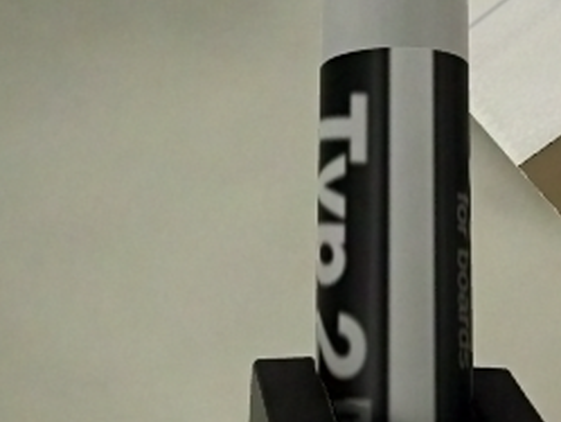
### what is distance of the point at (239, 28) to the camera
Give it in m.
approximately 0.325 meters

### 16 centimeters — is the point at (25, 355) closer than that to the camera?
no

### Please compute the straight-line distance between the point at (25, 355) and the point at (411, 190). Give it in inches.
approximately 9.0 inches

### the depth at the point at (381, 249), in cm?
approximately 15.6 centimeters

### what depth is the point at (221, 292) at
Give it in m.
approximately 0.362 meters

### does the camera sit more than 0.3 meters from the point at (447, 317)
no

